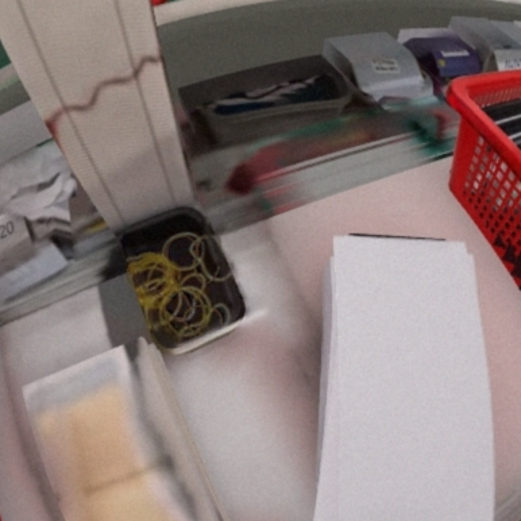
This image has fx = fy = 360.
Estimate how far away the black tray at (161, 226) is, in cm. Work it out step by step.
Real span ≈ 6.1 cm
Opposite edges: (137, 297), (228, 263)
Span in the image = √((228 − 137)² + (297 − 263)²) = 97 px
Depth = focal length × real span ÷ span in the image = 360 × 6.1 ÷ 97 = 22.6 cm
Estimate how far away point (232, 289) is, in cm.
22.3
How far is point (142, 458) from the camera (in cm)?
17.0
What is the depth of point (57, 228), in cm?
25.3
